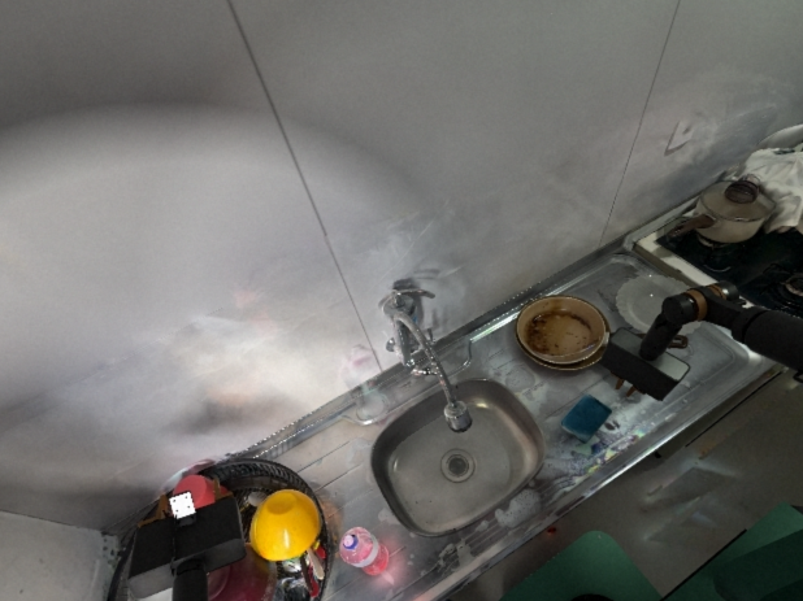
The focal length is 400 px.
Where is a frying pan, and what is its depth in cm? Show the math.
Pixel: (572, 325)
Edge pixels: (528, 350), (594, 309)
Size in the image = sqrt((594 - 528)^2 + (350 - 309)^2) = 78 px
Physical size ≈ 21.4 cm
Distance from the camera = focal length * physical size / size in the image = 400 * 21.4 / 78 = 109.7 cm
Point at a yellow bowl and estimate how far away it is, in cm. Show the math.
Pixel: (285, 526)
Edge pixels: (261, 503), (306, 548)
Size in the image = sqrt((306 - 261)^2 + (548 - 503)^2) = 64 px
Physical size ≈ 13.3 cm
Distance from the camera = focal length * physical size / size in the image = 400 * 13.3 / 64 = 83.1 cm
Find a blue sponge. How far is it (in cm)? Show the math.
Pixel: (584, 426)
Edge pixels: (571, 435), (600, 401)
Size in the image = sqrt((600 - 571)^2 + (435 - 401)^2) = 45 px
Physical size ≈ 11.3 cm
Distance from the camera = focal length * physical size / size in the image = 400 * 11.3 / 45 = 100.4 cm
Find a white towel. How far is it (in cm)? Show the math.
Pixel: (775, 169)
Edge pixels: (779, 225), (783, 149)
Size in the image = sqrt((783 - 779)^2 + (225 - 149)^2) = 76 px
Physical size ≈ 21.1 cm
Distance from the camera = focal length * physical size / size in the image = 400 * 21.1 / 76 = 111.1 cm
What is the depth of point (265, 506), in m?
0.823
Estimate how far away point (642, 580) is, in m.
1.310
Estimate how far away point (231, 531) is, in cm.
58.3
